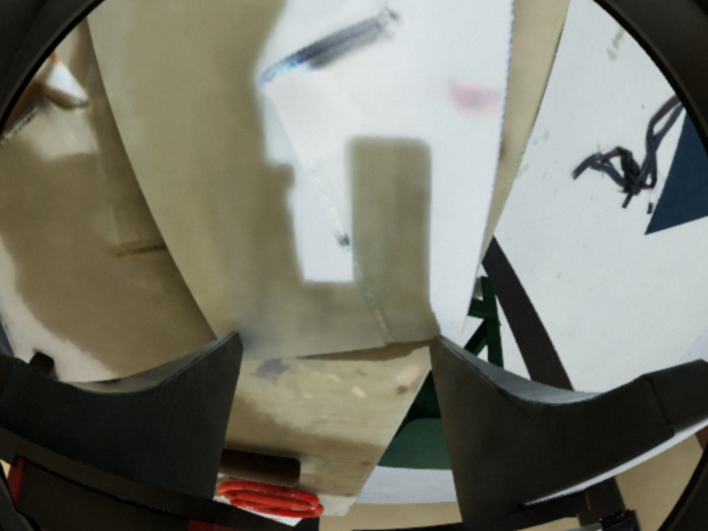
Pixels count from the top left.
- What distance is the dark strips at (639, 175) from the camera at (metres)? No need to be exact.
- About 0.72 meters
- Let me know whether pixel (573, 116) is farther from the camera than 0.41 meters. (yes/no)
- Yes
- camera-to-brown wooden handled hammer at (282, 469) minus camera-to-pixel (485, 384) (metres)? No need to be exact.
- About 0.13 meters
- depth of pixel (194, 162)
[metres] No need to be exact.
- About 0.10 meters
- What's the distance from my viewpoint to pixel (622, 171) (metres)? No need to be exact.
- About 0.72 meters
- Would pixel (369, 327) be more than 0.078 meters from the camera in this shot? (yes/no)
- Yes
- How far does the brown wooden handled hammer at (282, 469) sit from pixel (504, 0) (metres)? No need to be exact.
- About 0.28 meters
